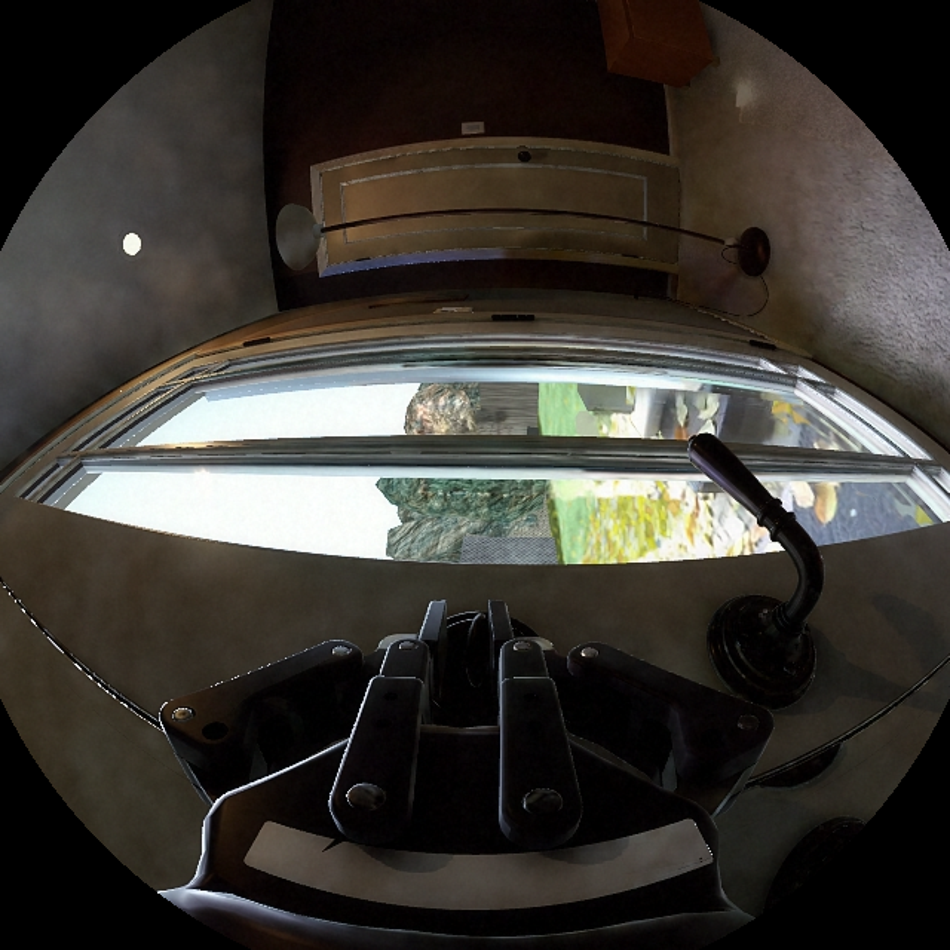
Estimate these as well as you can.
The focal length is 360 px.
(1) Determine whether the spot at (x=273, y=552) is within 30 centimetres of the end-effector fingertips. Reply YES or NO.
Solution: YES
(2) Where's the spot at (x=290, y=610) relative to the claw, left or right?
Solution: left
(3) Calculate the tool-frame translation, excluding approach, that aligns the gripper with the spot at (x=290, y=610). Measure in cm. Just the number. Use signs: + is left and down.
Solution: (9.4, 1.2)
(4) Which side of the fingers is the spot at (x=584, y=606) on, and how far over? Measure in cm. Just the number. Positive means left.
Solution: -5.6
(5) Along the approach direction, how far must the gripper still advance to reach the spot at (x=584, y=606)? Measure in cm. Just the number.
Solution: 2.6
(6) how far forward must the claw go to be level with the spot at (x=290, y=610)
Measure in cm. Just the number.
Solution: 2.5
